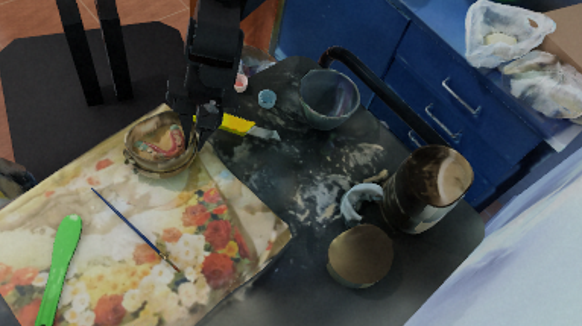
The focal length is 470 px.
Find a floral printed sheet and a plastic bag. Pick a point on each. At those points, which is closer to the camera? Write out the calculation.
Floral printed sheet: at (137, 323), depth ≈ 62.1 cm
Plastic bag: at (558, 90), depth ≈ 96.1 cm
Compare the depths: 62.1 < 96.1
Closer to the camera: floral printed sheet
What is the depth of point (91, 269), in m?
0.642
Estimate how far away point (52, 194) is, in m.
0.682
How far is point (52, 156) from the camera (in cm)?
140.7
